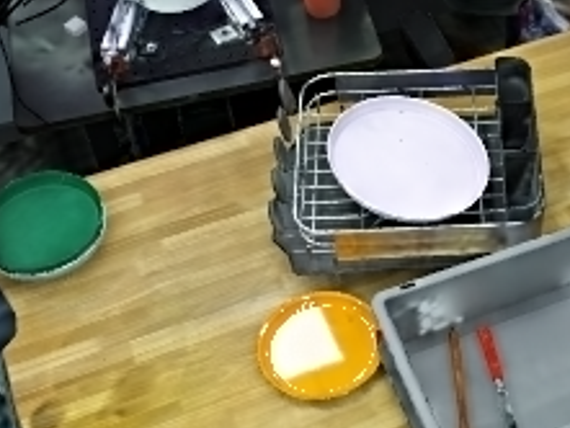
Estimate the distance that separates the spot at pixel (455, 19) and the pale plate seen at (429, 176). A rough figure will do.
about 5 ft
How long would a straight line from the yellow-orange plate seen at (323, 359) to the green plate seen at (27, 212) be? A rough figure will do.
about 2 ft
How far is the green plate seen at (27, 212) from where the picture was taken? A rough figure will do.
about 6 ft
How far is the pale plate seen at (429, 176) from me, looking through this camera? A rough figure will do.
about 6 ft
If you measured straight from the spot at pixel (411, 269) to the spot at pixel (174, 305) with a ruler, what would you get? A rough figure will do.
about 1 ft
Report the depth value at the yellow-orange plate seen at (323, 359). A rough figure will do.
about 6 ft
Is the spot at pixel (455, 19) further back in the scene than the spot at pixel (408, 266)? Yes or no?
yes
